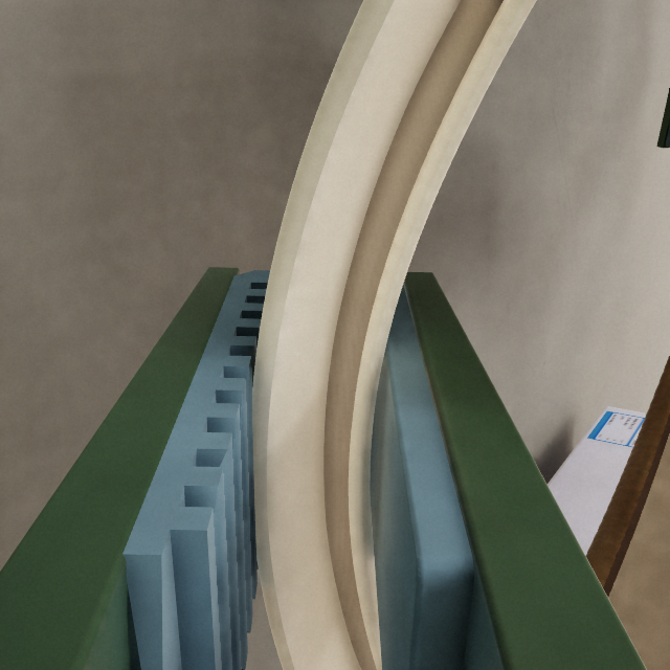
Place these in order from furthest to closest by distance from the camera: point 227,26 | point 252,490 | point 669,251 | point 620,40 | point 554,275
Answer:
point 669,251
point 620,40
point 554,275
point 227,26
point 252,490

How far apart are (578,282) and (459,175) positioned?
0.981 feet

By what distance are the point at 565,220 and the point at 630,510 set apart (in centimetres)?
44.9

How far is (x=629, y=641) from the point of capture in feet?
0.11

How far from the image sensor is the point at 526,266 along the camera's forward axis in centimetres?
57.6

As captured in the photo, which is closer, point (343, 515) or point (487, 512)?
point (487, 512)

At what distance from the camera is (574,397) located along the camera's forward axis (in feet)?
2.47

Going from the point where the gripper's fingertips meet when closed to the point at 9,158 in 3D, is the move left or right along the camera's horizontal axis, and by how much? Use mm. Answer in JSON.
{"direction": "left", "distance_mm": 94}

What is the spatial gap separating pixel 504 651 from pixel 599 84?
0.71m

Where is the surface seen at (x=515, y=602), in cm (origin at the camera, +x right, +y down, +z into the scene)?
(0.9, 1.3, 3.4)

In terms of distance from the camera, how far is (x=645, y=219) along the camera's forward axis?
35.17 inches

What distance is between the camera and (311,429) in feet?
0.22

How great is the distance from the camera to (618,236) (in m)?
0.80

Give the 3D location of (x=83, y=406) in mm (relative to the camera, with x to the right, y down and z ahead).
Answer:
(-86, 25, 246)

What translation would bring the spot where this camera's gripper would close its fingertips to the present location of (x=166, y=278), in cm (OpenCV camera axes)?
(-6.1, -2.5, 18.5)

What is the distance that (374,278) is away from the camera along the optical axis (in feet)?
0.20

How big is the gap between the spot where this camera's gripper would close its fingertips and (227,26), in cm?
22.8

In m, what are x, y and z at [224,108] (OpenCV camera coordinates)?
(-0.043, -0.088, 0.279)

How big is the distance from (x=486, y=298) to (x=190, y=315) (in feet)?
1.54

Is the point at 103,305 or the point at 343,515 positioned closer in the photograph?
the point at 343,515

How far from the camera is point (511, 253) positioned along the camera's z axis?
0.55 metres

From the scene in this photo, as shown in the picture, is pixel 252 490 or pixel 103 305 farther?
pixel 103 305

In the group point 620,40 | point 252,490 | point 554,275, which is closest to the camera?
point 252,490

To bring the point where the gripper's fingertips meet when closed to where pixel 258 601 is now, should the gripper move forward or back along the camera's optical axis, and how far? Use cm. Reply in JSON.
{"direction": "forward", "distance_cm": 26.4}

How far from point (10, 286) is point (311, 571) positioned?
0.18 m

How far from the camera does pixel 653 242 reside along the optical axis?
95.4 centimetres

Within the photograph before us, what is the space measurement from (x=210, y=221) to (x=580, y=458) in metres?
0.48
